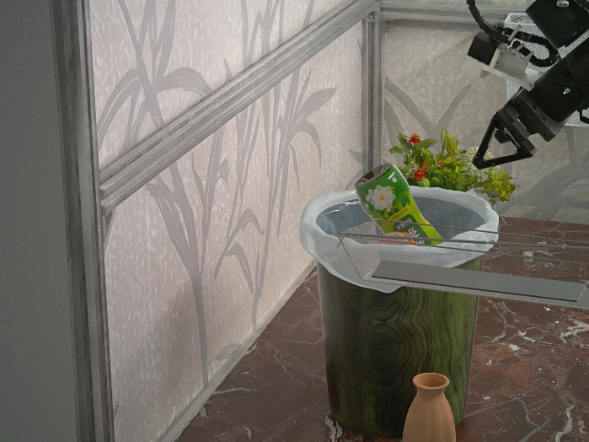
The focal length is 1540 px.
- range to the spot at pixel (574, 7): 1.75 m
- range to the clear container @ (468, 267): 1.52 m
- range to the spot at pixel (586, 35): 2.54 m
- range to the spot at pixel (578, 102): 1.79 m
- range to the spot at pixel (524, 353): 2.20 m
